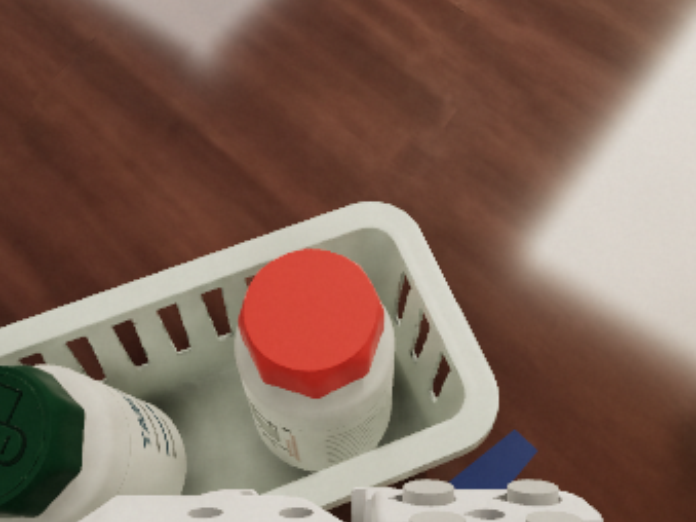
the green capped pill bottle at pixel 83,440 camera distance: 25.1 centimetres
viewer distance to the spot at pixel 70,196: 37.0 centimetres
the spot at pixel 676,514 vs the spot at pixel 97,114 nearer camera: the spot at pixel 676,514
